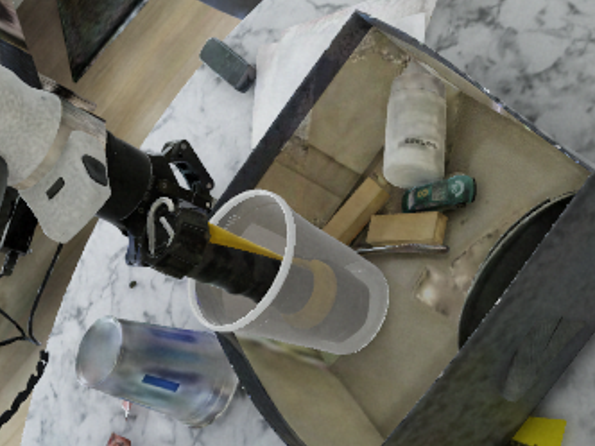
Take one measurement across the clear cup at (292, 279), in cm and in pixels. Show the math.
Real size ≈ 9.5 cm
Edge pixels: (271, 338), (313, 225)
Apparent size = √((313 − 271)² + (338 − 225)²) = 121 px
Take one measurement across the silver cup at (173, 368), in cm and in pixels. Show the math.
Real size ≈ 14.8 cm
Edge pixels: (84, 334), (234, 392)
Apparent size = √((234 − 84)² + (392 − 334)²) = 161 px
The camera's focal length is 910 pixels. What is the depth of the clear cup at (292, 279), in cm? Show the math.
Depth = focal length × real size ÷ apparent size = 910 × 9.5 ÷ 121 = 71.4 cm
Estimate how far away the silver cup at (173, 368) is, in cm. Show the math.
Depth = focal length × real size ÷ apparent size = 910 × 14.8 ÷ 161 = 83.7 cm
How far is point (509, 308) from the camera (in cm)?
57.8
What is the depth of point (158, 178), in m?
0.872
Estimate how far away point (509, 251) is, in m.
0.617
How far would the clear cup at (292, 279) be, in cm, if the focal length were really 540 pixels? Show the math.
Depth = focal length × real size ÷ apparent size = 540 × 9.5 ÷ 121 = 42.4 cm
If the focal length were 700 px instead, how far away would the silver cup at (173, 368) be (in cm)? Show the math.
Depth = focal length × real size ÷ apparent size = 700 × 14.8 ÷ 161 = 64.3 cm
